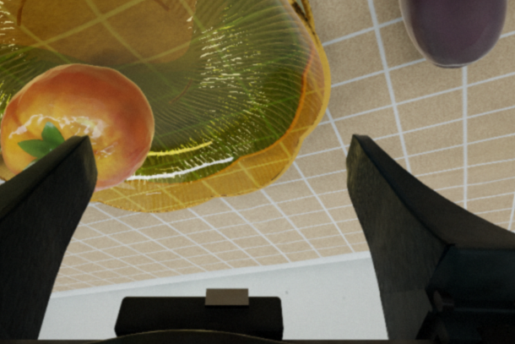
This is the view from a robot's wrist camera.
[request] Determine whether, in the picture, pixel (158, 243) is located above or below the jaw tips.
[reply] below
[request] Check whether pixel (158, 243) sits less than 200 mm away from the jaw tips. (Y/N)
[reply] N
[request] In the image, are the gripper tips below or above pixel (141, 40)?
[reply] below
